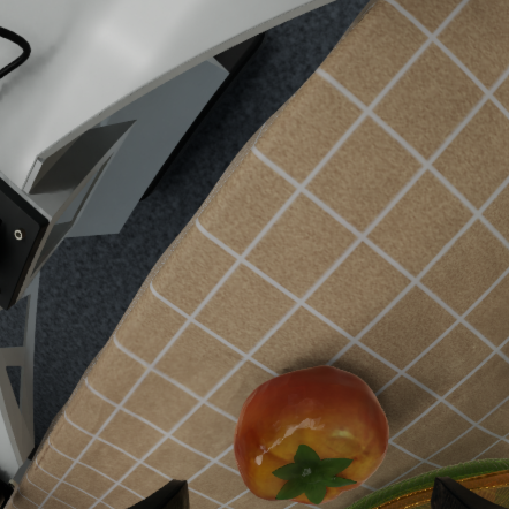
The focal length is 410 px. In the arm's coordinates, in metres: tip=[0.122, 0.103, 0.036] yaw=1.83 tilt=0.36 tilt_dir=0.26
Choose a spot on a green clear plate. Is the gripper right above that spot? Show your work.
Green clear plate: at (418, 483)
Spot straight below the gripper: (307, 450)
Error right in the picture ≈ 0.076 m
Error up in the picture ≈ -0.083 m
Picture right, in the arm's axes = (cos(yaw), sin(yaw)) = (cos(1.83), sin(1.83)) = (-0.256, 0.967)
Picture up, in the arm's axes = (-sin(yaw), cos(yaw)) = (-0.967, -0.256)
Move = error right × picture right + error up × picture up = 0.076 × (-0.256, 0.967) + (-0.083) × (-0.967, -0.256) = (0.061, 0.095) m
Goal = tip + move = (0.122, 0.103) + (0.061, 0.095) = (0.183, 0.198) m
Length of the move = √(0.061² + 0.095²) = 0.113 m
Lined up (within 0.02 m)? 0.113 ≥ 0.02, so no
